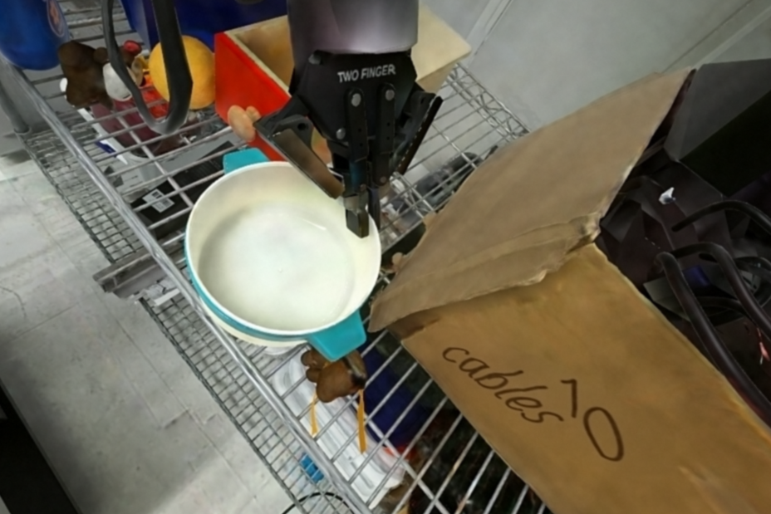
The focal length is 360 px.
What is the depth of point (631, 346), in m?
0.179
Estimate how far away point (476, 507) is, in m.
0.641
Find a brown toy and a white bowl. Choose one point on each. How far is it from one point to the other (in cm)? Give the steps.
Brown toy: pixel (344, 372), depth ≈ 27.3 cm
White bowl: pixel (291, 260), depth ≈ 29.4 cm
Gap across the image ≈ 9.4 cm
Depth gap = 29.4 − 27.3 = 2.1 cm
Total distance = √(gap across the image² + depth gap²) = √(9.4² + 2.1²) = 9.6 cm
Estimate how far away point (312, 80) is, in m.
0.195
